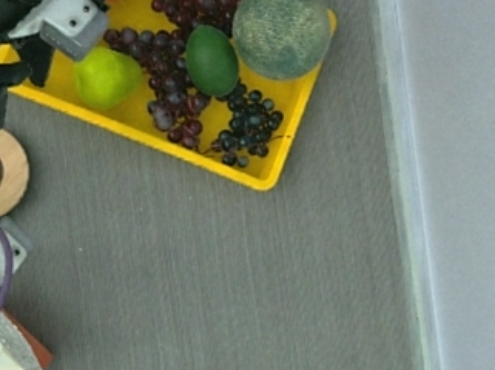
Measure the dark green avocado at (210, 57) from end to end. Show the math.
Actual size ≈ 9.1 cm
Edge pixels: (199, 24), (223, 95)
Apparent size = √((223 − 199)² + (95 − 24)²) = 75 px
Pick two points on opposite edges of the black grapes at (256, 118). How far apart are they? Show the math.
Actual size ≈ 7.2 cm
Edge pixels: (228, 125), (282, 112)
Apparent size = √((282 − 228)² + (125 − 112)²) = 56 px
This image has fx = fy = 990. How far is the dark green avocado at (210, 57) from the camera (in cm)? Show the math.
Distance from the camera = focal length × actual size ÷ apparent size = 990 × 9.1 ÷ 75 = 120.1 cm
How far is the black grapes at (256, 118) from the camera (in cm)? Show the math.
Distance from the camera = focal length × actual size ÷ apparent size = 990 × 7.2 ÷ 56 = 127.3 cm
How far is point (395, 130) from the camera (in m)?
1.348
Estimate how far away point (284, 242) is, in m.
1.296
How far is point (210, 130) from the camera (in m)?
1.292
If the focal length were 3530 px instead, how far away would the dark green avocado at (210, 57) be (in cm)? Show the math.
Distance from the camera = focal length × actual size ÷ apparent size = 3530 × 9.1 ÷ 75 = 428.3 cm
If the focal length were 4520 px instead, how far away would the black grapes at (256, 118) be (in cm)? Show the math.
Distance from the camera = focal length × actual size ÷ apparent size = 4520 × 7.2 ÷ 56 = 581.1 cm
